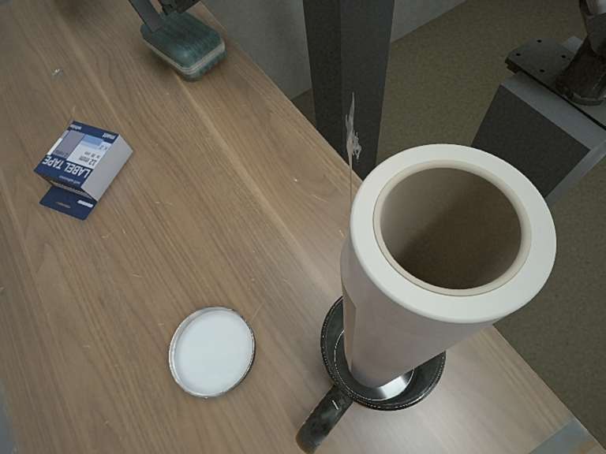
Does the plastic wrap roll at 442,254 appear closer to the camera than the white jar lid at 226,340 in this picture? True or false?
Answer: True.
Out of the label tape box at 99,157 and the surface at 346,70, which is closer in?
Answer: The label tape box at 99,157.
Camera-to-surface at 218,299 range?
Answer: 0.417 metres.
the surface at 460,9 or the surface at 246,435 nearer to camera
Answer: The surface at 246,435.
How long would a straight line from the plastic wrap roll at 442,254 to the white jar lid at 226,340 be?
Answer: 0.309 metres.
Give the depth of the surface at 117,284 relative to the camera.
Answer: 0.437 metres.
